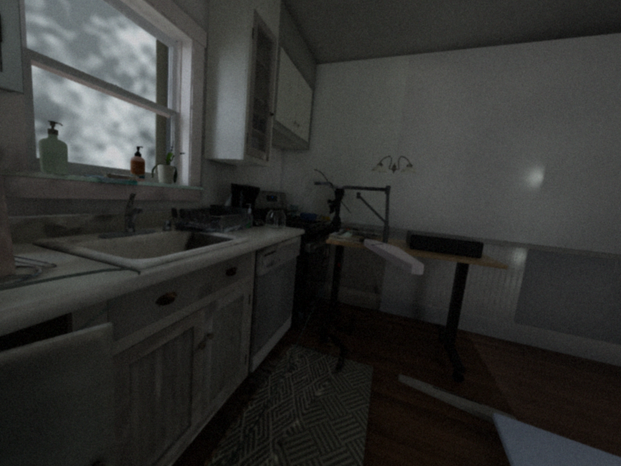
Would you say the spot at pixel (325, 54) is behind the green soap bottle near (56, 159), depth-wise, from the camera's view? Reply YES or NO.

YES.

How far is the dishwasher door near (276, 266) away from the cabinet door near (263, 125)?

It comes to 104 centimetres.

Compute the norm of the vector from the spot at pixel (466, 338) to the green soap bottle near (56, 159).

Looks like 307 centimetres.

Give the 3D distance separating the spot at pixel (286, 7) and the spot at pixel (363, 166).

They're about 148 centimetres apart.

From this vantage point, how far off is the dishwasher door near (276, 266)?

153 centimetres, roughly.

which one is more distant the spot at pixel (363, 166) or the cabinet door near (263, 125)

The more distant is the spot at pixel (363, 166).

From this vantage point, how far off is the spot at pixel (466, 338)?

Its depth is about 230 centimetres.

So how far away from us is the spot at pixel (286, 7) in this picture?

182 centimetres, roughly.

